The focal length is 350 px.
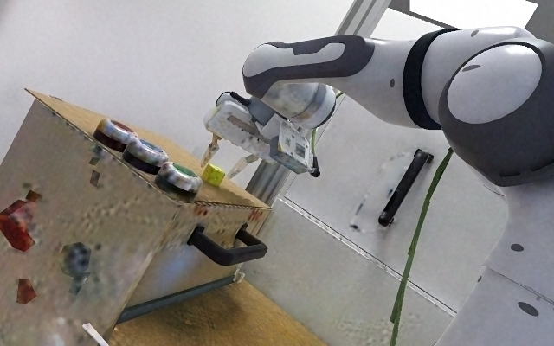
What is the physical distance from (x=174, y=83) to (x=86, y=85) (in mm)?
544

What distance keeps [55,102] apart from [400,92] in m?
0.659

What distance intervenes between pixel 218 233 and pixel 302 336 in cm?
33.8

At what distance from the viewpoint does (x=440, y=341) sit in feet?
0.930

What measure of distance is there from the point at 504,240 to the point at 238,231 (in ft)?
1.956

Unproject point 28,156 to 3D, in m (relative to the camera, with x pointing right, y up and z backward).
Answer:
(-0.459, 0.030, -0.654)

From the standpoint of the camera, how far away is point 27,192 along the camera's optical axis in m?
0.643

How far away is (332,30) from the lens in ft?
4.547

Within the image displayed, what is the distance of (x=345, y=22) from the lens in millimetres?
935

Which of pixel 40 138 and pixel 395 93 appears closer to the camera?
pixel 395 93

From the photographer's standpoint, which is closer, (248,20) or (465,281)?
(465,281)

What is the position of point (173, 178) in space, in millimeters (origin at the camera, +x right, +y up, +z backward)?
(-159, -9, -545)

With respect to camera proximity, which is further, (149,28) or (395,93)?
(149,28)

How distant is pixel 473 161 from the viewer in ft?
0.935

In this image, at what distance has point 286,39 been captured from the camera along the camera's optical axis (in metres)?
1.450

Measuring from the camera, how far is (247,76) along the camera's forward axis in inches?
23.08

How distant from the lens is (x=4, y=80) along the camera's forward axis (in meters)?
2.046
